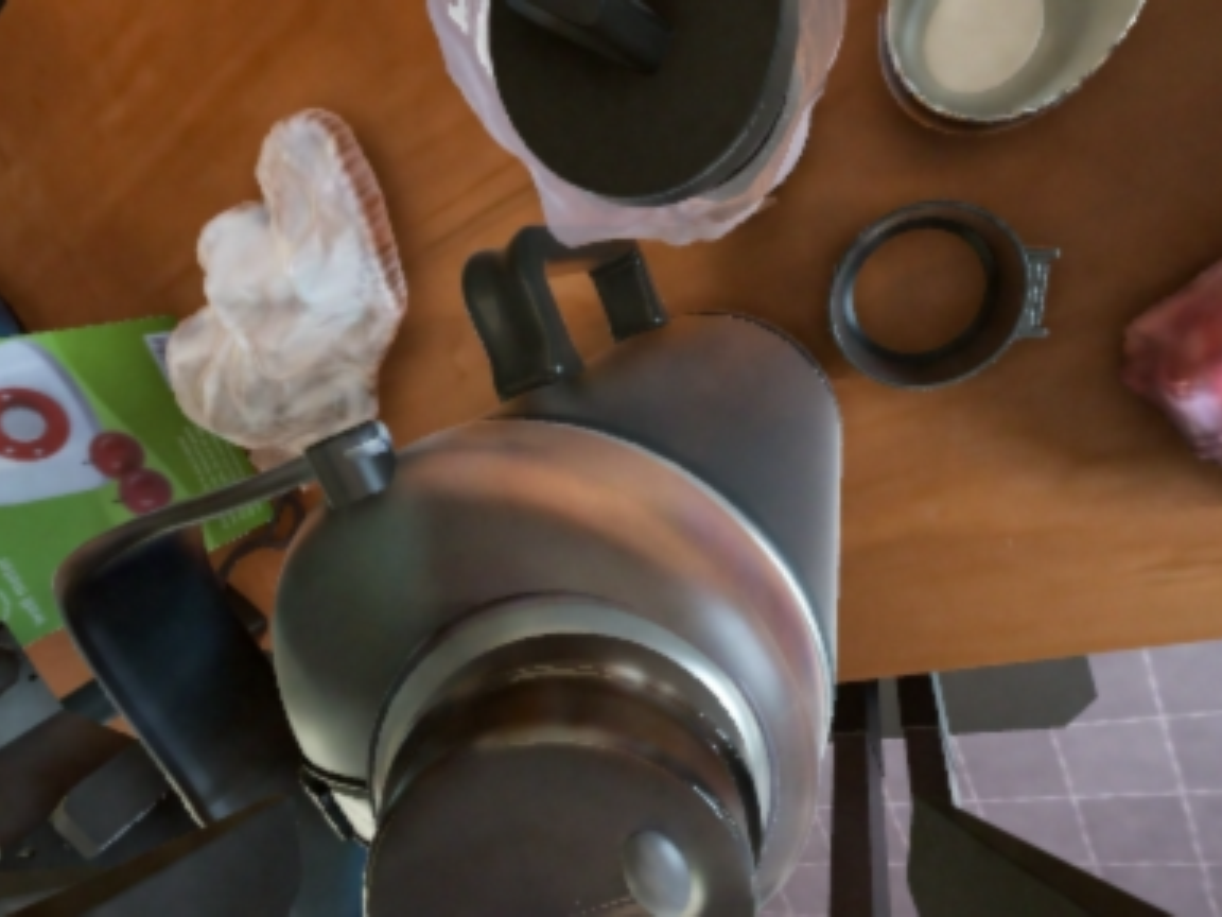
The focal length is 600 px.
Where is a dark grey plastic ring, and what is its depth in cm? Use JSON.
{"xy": [991, 326], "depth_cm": 26.1}
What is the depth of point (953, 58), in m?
0.236
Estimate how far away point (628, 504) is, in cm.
10.6
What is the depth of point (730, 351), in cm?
22.0
